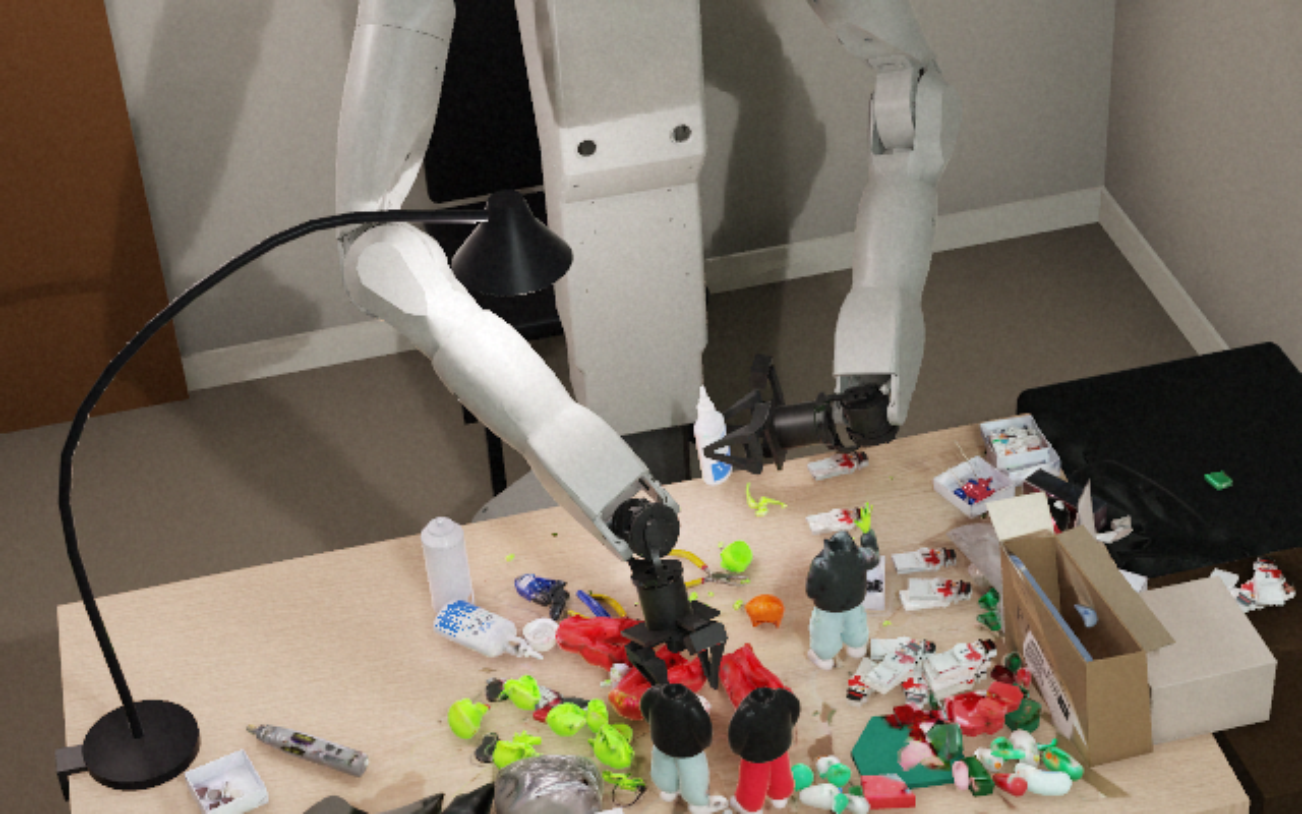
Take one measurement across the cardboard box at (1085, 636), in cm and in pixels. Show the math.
True size ≈ 33.9 cm
Opposite edges: (996, 500), (1151, 736)
Apparent size = sqrt((1151 - 996)^2 + (736 - 500)^2) = 282 px
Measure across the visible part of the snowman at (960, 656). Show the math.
True size ≈ 8.2 cm
Opposite edges: (931, 666), (996, 646)
Apparent size = sqrt((996 - 931)^2 + (666 - 646)^2) = 68 px
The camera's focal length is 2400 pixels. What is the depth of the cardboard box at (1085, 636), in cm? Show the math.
Distance from the camera = focal length * true size / apparent size = 2400 * 33.9 / 282 = 288.5 cm
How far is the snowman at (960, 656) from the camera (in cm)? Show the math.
Distance from the camera = focal length * true size / apparent size = 2400 * 8.2 / 68 = 289.4 cm
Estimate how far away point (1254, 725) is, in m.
2.815
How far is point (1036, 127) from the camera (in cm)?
488.9
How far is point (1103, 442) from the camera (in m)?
3.258
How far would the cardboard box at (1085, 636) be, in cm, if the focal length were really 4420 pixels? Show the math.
Distance from the camera = focal length * true size / apparent size = 4420 * 33.9 / 282 = 531.3 cm
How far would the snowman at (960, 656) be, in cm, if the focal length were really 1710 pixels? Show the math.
Distance from the camera = focal length * true size / apparent size = 1710 * 8.2 / 68 = 206.2 cm
